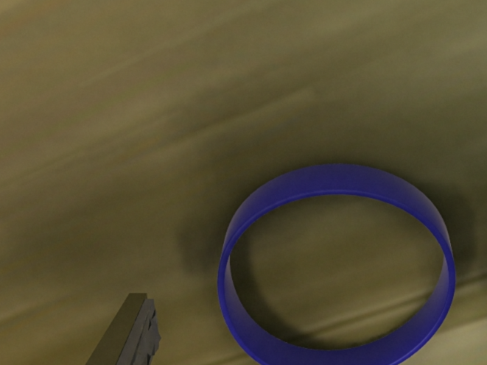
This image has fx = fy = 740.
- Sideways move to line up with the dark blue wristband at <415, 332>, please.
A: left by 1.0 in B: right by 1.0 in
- B: right by 1.0 in
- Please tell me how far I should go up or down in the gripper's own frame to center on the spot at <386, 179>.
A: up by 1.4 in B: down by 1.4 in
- A: up by 1.4 in
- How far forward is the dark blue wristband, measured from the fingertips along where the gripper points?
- 0.6 in
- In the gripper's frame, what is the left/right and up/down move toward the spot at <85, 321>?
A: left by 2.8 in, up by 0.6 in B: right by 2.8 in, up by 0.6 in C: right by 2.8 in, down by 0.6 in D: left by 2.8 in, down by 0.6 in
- D: left by 2.8 in, down by 0.6 in
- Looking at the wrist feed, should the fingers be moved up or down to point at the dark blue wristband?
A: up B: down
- B: down
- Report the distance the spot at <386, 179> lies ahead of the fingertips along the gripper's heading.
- 0.4 in
